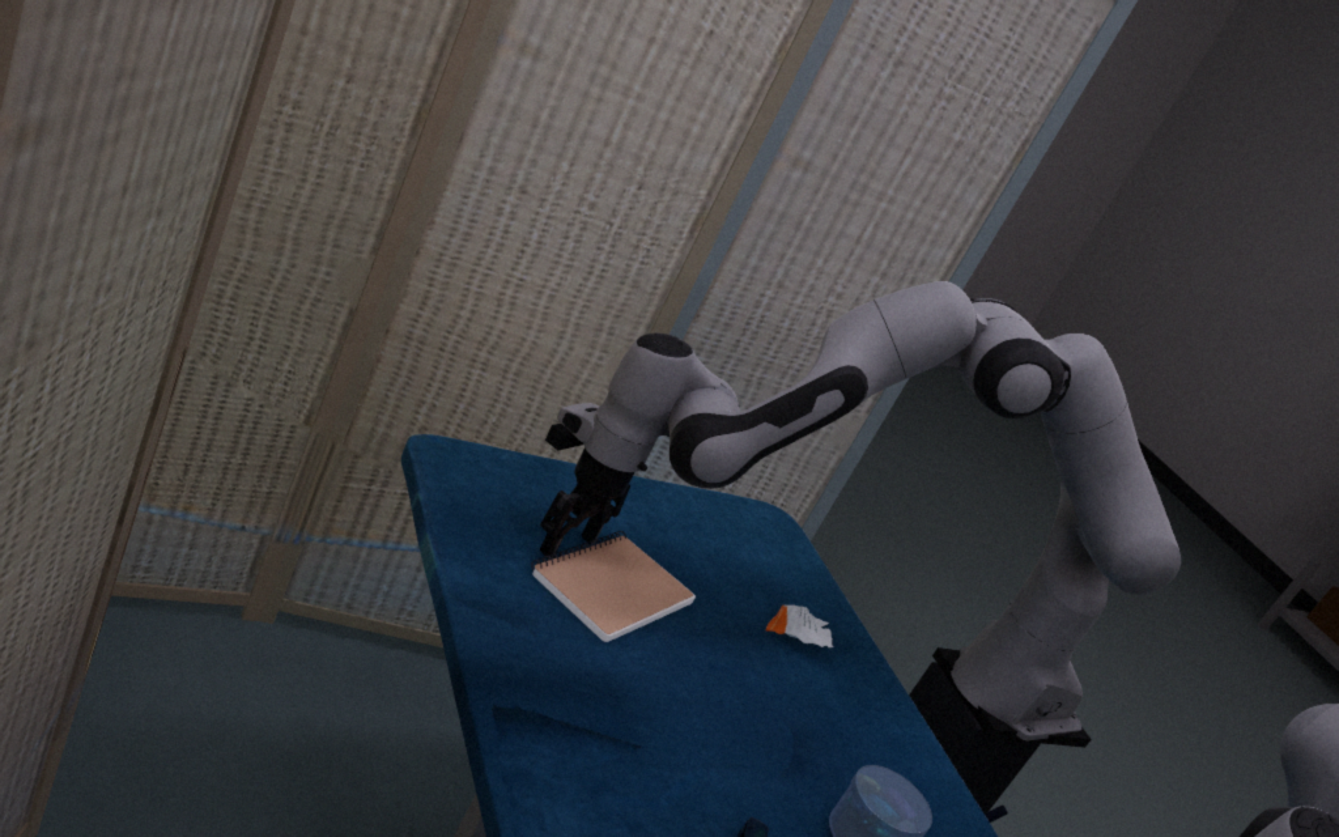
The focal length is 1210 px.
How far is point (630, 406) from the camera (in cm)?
153.0
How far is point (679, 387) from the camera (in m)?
1.54
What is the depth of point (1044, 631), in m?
1.72
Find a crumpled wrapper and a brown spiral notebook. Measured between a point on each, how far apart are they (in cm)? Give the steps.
Crumpled wrapper: pixel (811, 625), depth ≈ 171.5 cm
Brown spiral notebook: pixel (602, 591), depth ≈ 160.0 cm
Gap across the image ≈ 29.8 cm
Depth gap = 171.5 - 160.0 = 11.5 cm
Straight-line distance = √(gap across the image² + depth gap²) = √(29.8² + 11.5²) = 31.9 cm
